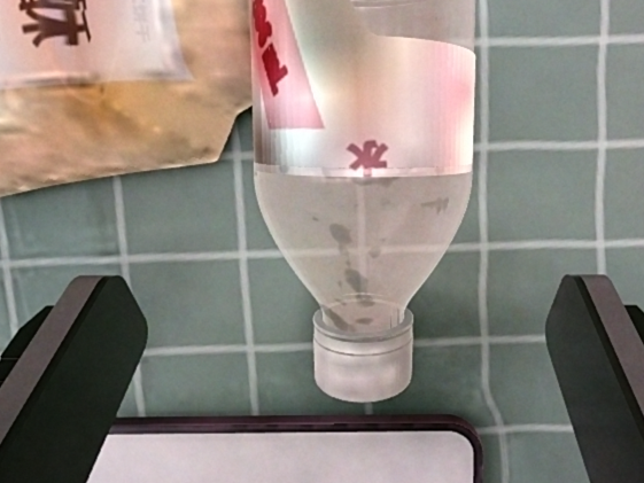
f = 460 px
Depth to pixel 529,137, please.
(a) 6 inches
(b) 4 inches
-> (a)
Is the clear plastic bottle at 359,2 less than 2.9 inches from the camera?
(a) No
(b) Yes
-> (a)
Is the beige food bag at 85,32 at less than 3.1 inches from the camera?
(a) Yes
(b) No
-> (b)
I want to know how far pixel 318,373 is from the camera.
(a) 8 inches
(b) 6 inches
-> (b)
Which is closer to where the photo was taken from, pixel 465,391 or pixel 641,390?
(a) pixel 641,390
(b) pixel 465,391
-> (a)
